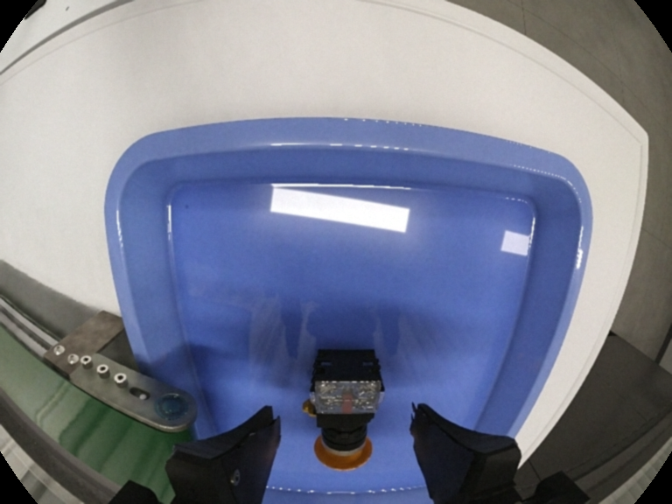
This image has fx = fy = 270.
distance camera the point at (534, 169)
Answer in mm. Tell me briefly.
It's roughly 91 millimetres from the lens.
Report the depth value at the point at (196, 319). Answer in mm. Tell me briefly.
About 141 millimetres.
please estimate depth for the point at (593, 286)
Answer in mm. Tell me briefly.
Roughly 141 millimetres.
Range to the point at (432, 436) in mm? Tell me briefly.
87 millimetres or so.
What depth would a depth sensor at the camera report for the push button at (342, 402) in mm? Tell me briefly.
The push button at (342, 402) sits about 119 millimetres away.
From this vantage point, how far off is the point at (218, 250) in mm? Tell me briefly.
The depth is 131 millimetres.
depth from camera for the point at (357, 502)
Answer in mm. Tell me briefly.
Depth: 178 millimetres.
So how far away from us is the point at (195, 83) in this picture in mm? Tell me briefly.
About 112 millimetres from the camera.
